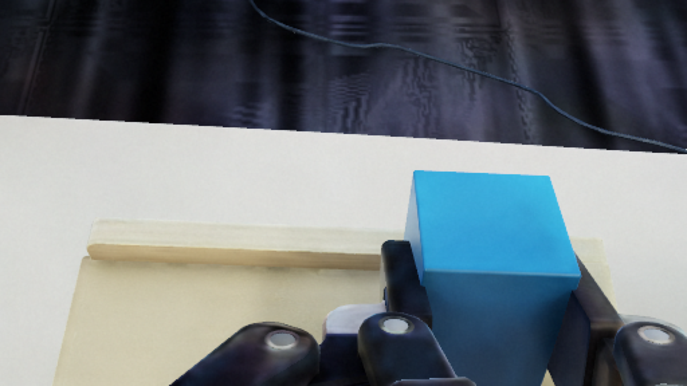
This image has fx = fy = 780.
Compute the norm of the vector from the spot at pixel (248,316) to the spot at pixel (344,83). (Unit: centimetres) A rough figure will do. Leave out the unit.
Answer: 125
Please tell me the depth of the spot at pixel (255,258) as seen from the camera. (Unit: centimetres) A rough figure will do. Leave out the unit.
Answer: 20
Tell me whether the spot at pixel (495,255) is closer to the camera than the spot at pixel (185,290). Reply YES or NO.
Answer: YES
i need the depth for the spot at pixel (667,381)
(Unit: centimetres) A rough figure will do. Leave out the unit.
Answer: 11
Tell me the distance between the camera and the spot at pixel (248,316). (Unit: centimetres) A rough figure will do. Leave out the unit.
Answer: 20
What's the z-distance of the spot at pixel (601,93) from the camera? (Unit: centimetres) A rough figure will do. Leave out the unit.
Answer: 144
